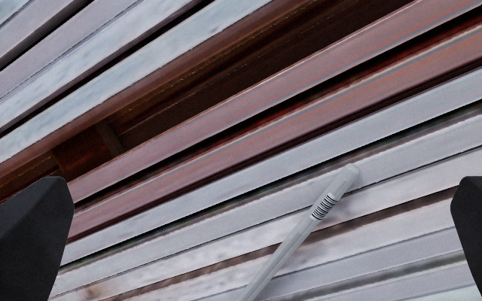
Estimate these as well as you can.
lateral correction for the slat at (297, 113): right
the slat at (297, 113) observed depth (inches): 8.1
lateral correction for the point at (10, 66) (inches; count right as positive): -6.2
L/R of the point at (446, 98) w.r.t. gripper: right
